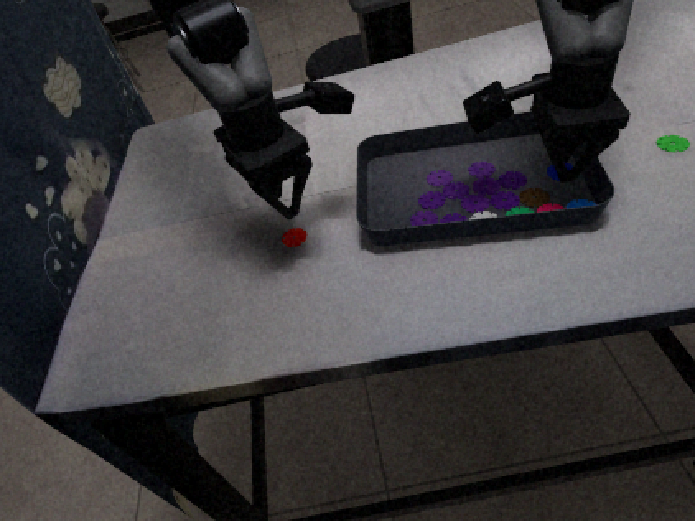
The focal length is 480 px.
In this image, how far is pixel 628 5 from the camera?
0.433 m

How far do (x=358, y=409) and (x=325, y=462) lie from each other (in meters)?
0.149

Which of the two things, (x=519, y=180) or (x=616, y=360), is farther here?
(x=616, y=360)

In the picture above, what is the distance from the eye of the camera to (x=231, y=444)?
1.226 metres

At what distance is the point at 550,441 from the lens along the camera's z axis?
1109mm

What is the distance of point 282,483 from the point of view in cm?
114.2

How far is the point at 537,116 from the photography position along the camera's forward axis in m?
0.523

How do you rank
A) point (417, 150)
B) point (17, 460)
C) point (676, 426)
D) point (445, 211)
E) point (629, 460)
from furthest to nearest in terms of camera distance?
point (17, 460)
point (676, 426)
point (629, 460)
point (417, 150)
point (445, 211)

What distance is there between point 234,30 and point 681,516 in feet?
3.806

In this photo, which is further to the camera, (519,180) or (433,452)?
(433,452)

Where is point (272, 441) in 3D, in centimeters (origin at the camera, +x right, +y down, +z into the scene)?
(-18.9, 45.0, 121.4)

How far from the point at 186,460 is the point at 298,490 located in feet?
1.862

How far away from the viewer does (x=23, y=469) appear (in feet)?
4.189

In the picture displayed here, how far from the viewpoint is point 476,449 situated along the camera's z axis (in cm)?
112.3

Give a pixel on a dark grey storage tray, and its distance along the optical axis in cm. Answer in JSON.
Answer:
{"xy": [386, 155], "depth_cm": 66.7}

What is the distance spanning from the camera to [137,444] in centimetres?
55.1

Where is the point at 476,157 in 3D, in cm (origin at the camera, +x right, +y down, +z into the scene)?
(16.7, -13.5, 63.2)

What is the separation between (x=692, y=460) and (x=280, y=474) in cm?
87.4
